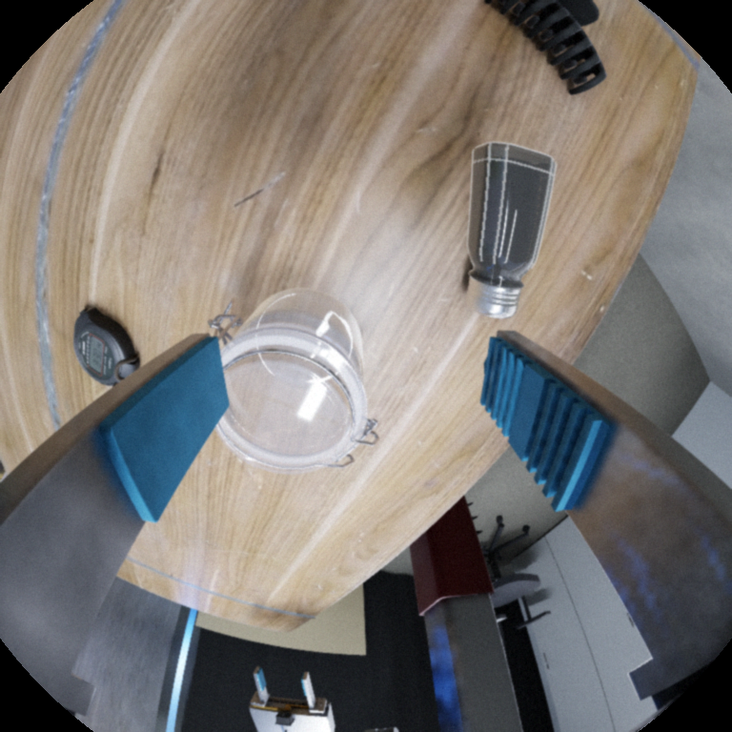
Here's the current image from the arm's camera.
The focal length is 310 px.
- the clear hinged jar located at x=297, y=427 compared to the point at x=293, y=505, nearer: The clear hinged jar located at x=297, y=427
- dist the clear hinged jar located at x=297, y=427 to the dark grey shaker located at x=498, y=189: 15.3 centimeters
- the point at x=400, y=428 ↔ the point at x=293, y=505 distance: 14.8 centimeters
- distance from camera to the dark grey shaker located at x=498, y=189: 13.3 centimeters
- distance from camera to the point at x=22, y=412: 23.7 centimeters
